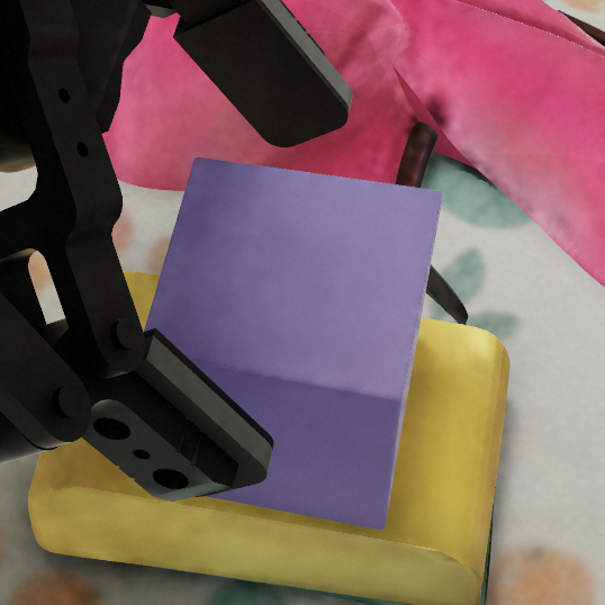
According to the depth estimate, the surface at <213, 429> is 26.2 cm from the camera.
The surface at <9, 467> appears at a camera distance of 35.6 cm.
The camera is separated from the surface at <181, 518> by 32.2 cm.
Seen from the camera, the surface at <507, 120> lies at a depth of 40.6 cm.
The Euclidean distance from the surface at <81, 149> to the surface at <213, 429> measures 5.4 cm.
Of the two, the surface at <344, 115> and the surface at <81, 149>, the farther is the surface at <344, 115>.
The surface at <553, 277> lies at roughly 39.5 cm from the camera.
